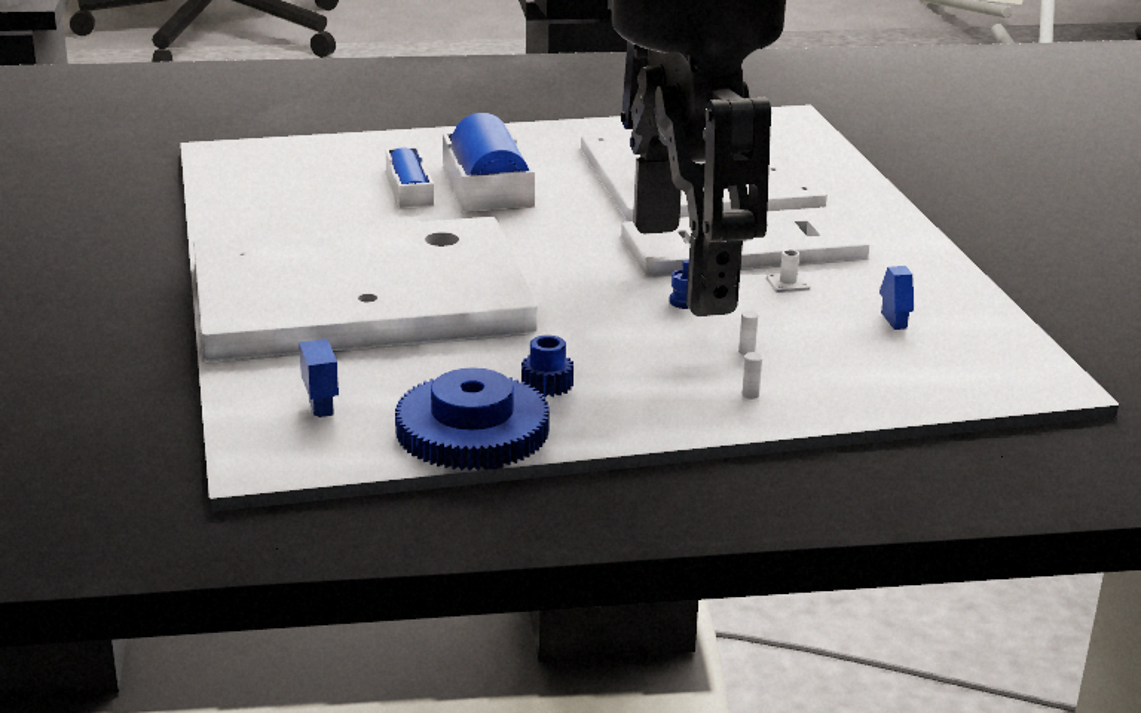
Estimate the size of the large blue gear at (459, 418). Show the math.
Real span: about 6.2 cm
Edge pixels: (395, 418), (549, 418)
Span in pixels = 549 - 395 = 154 px
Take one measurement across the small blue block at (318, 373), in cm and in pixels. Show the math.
Real span: about 3.2 cm
Edge pixels: (316, 340), (322, 417)
Span in pixels = sqrt((322 - 316)^2 + (417 - 340)^2) = 77 px
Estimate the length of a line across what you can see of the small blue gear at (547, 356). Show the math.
Real span: about 2.6 cm
Edge pixels: (547, 334), (547, 394)
Span in pixels = 394 - 334 = 60 px
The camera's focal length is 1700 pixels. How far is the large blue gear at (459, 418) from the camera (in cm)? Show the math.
Distance = focal length * real span / span in pixels = 1700 * 6.2 / 154 = 68.4 cm
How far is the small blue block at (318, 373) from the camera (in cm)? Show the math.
Distance = focal length * real span / span in pixels = 1700 * 3.2 / 77 = 70.6 cm
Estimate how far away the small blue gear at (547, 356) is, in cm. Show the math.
Distance = focal length * real span / span in pixels = 1700 * 2.6 / 60 = 73.7 cm
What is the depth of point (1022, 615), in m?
2.061
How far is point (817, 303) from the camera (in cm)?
81.2
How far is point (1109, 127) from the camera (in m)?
1.055
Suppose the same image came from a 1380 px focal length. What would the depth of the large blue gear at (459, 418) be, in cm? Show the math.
Distance = focal length * real span / span in pixels = 1380 * 6.2 / 154 = 55.6 cm
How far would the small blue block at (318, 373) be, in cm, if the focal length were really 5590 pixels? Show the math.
Distance = focal length * real span / span in pixels = 5590 * 3.2 / 77 = 232.3 cm
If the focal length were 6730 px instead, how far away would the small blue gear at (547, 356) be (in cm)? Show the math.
Distance = focal length * real span / span in pixels = 6730 * 2.6 / 60 = 291.6 cm
